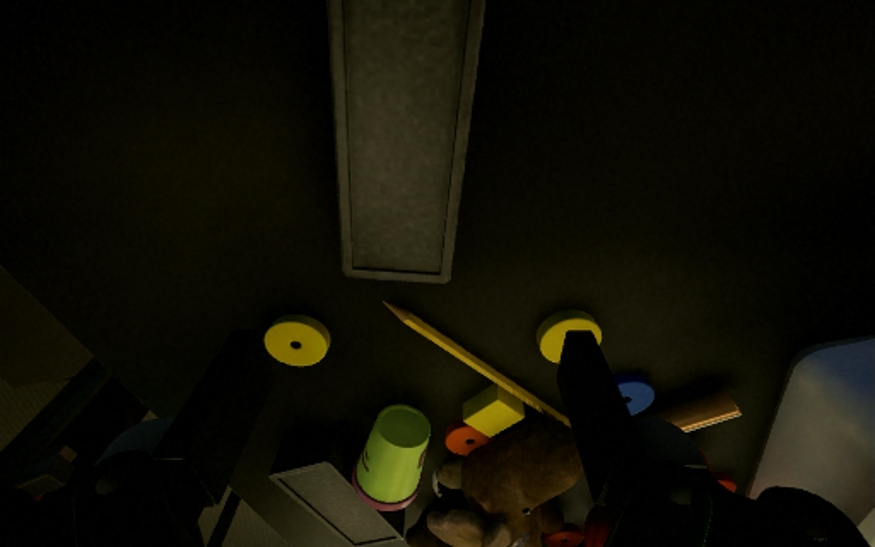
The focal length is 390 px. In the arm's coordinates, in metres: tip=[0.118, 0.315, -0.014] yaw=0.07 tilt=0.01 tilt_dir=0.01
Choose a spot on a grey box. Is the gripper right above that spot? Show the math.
Grey box: pixel (399, 152)
Where the gripper would land: (419, 239)
Offset right in the image ≈ -0.006 m
Offset up in the image ≈ 0.038 m
Image right, in the arm's axes = (cos(yaw), sin(yaw)) = (cos(0.07), sin(0.07)) = (0.998, 0.070)
Image up, in the arm's axes = (-sin(yaw), cos(yaw)) = (-0.070, 0.998)
Move = offset right × image right + offset up × image up = -0.006 × (0.998, 0.070) + 0.038 × (-0.070, 0.998) = (-0.009, 0.038) m
Target = tip + move = (0.118, 0.315) + (-0.009, 0.038) = (0.109, 0.353) m
Distance to move = √((-0.009)² + 0.038²) = 0.039 m
Lined up (within 0.02 m)? 0.039 ≥ 0.02, so no
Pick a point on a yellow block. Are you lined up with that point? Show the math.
Yellow block: pixel (496, 400)
Where the gripper would land: (419, 239)
Offset right in the image ≈ 0.045 m
Offset up in the image ≈ -0.122 m
Image right, in the arm's axes = (cos(yaw), sin(yaw)) = (cos(0.07), sin(0.07)) = (0.998, 0.070)
Image up, in the arm's axes = (-sin(yaw), cos(yaw)) = (-0.070, 0.998)
Move = offset right × image right + offset up × image up = 0.045 × (0.998, 0.070) + (-0.122) × (-0.070, 0.998) = (0.053, -0.119) m
Target = tip + move = (0.118, 0.315) + (0.053, -0.119) = (0.171, 0.196) m
Distance to move = √(0.053² + (-0.119)²) = 0.130 m
Lined up (within 0.02 m)? 0.130 ≥ 0.02, so no
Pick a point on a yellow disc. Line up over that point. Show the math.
Yellow disc: pixel (291, 347)
Where the gripper would land: (419, 239)
Offset right in the image ≈ -0.078 m
Offset up in the image ≈ -0.081 m
Image right, in the arm's axes = (cos(yaw), sin(yaw)) = (cos(0.07), sin(0.07)) = (0.998, 0.070)
Image up, in the arm's axes = (-sin(yaw), cos(yaw)) = (-0.070, 0.998)
Move = offset right × image right + offset up × image up = -0.078 × (0.998, 0.070) + (-0.081) × (-0.070, 0.998) = (-0.072, -0.086) m
Target = tip + move = (0.118, 0.315) + (-0.072, -0.086) = (0.046, 0.229) m
Distance to move = √((-0.072)² + (-0.086)²) = 0.112 m
Already lined up (within 0.02 m)? 0.112 ≥ 0.02, so no
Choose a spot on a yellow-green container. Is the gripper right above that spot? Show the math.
Yellow-green container: pixel (388, 452)
Where the gripper would land: (419, 239)
Offset right in the image ≈ -0.023 m
Offset up in the image ≈ -0.146 m
Image right, in the arm's axes = (cos(yaw), sin(yaw)) = (cos(0.07), sin(0.07)) = (0.998, 0.070)
Image up, in the arm's axes = (-sin(yaw), cos(yaw)) = (-0.070, 0.998)
Move = offset right × image right + offset up × image up = -0.023 × (0.998, 0.070) + (-0.146) × (-0.070, 0.998) = (-0.013, -0.147) m
Target = tip + move = (0.118, 0.315) + (-0.013, -0.147) = (0.105, 0.168) m
Distance to move = √((-0.013)² + (-0.147)²) = 0.148 m
Lined up (within 0.02 m)? 0.148 ≥ 0.02, so no
